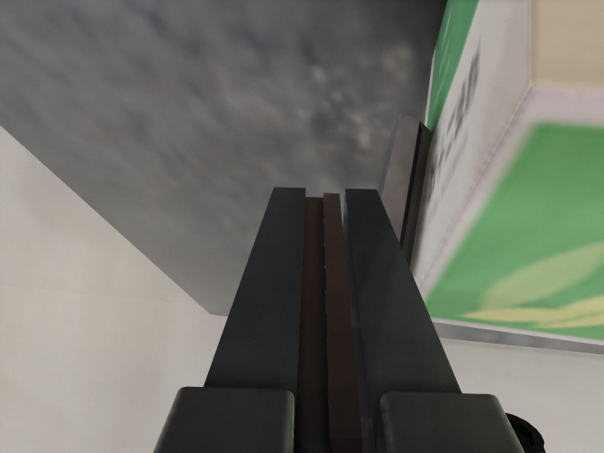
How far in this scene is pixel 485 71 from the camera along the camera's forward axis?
7.7cm

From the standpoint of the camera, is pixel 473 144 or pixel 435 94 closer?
pixel 473 144

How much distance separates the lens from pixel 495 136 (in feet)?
0.214

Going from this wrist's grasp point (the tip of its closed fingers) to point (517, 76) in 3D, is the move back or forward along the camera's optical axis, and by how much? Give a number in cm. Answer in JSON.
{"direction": "back", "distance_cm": 1.7}

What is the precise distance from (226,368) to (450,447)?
0.059 feet

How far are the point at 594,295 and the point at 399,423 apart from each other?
0.083 metres

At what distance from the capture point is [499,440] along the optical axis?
0.030 meters

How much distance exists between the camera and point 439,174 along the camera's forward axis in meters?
0.106

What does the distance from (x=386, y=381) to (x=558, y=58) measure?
3.6 cm

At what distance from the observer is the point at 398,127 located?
120 millimetres

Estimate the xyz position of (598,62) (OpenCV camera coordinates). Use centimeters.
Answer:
(2.8, -1.6, 5.5)

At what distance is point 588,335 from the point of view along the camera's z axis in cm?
12.1

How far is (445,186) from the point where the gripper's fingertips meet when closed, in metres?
0.030

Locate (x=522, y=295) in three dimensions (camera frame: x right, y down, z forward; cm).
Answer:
(4.0, 1.2, 10.6)

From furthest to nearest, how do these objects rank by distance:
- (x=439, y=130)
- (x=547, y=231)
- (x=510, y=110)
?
(x=439, y=130)
(x=547, y=231)
(x=510, y=110)

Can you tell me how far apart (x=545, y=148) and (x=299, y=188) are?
0.096 ft

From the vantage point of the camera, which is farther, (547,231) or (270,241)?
(547,231)

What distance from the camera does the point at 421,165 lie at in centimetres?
12.0

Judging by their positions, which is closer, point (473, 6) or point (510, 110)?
point (510, 110)

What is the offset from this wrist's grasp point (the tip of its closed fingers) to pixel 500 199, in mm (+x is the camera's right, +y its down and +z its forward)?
(23, -6, -2)

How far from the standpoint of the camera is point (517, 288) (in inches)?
4.06

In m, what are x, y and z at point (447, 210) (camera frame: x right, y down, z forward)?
(0.023, -0.002, 0.090)

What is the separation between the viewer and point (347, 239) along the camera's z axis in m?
0.066

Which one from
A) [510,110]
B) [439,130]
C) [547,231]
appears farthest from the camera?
[439,130]

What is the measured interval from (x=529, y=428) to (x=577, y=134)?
0.405 feet
